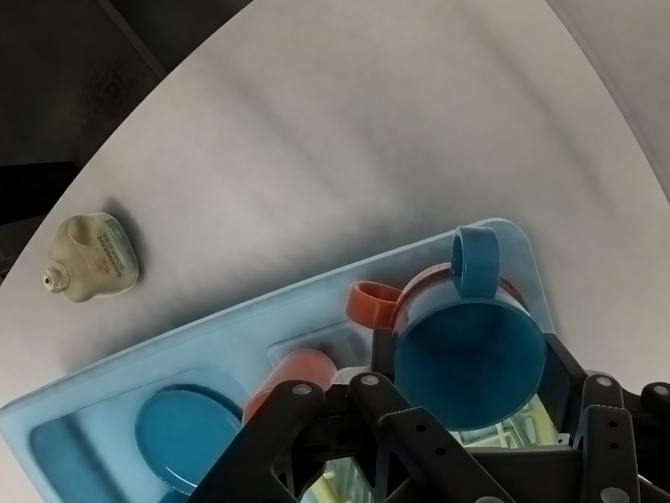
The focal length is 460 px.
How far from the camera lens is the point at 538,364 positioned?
0.500 feet

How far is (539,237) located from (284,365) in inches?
8.09

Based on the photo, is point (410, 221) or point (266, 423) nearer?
point (266, 423)

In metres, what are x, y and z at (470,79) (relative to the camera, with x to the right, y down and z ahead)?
(0.088, -0.119, 0.288)

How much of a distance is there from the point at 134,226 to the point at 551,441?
12.60 inches

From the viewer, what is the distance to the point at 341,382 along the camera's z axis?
0.425 feet

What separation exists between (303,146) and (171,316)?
0.16m

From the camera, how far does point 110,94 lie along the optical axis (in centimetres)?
77.5

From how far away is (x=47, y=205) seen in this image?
72.0 cm

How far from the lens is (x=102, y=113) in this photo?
78.3 cm

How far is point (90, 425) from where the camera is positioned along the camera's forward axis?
321 millimetres

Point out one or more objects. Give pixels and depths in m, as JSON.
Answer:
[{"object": "cream soap bottle", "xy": [87, 273], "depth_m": 0.267}]

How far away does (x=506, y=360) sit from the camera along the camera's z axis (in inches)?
6.88

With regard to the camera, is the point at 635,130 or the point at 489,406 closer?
the point at 489,406

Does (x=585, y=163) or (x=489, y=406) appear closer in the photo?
(x=489, y=406)

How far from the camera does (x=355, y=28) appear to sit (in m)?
0.29

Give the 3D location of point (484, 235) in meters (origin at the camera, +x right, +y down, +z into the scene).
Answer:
(0.048, -0.006, 0.144)

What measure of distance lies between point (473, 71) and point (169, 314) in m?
0.28
